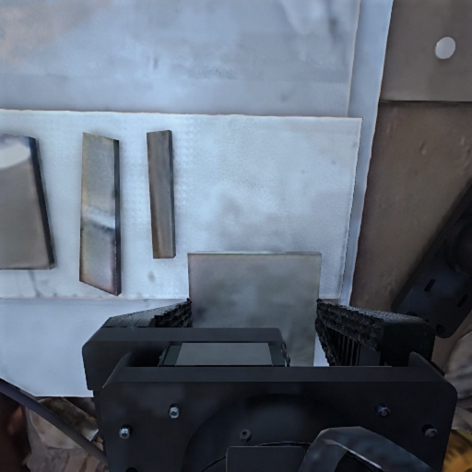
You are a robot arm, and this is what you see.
Prompt: Give the up/down error between the gripper's forward axis and the thin grey offcut seen at (163, 238), measured in the wrist camera view.
Options: 1.5 inches down | 1.5 inches up
Response: 1.5 inches up

Prompt: What's the along-axis gap between the gripper tips and the thin grey offcut seen at (163, 238)?
Options: 4.4 inches | 2.1 inches | 9.1 inches
Response: 2.1 inches

Prompt: Does the thin grey offcut seen at (163, 238) appear on the right-hand side relative to the gripper?
Options: Yes | No
Response: No

